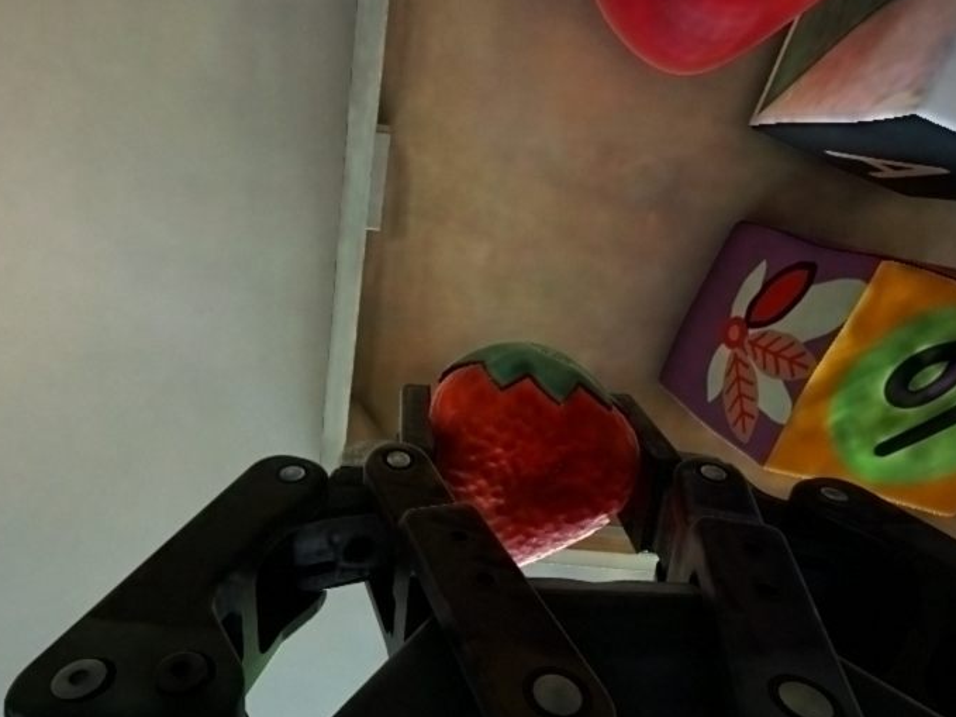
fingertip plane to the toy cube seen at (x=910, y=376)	4.0cm.
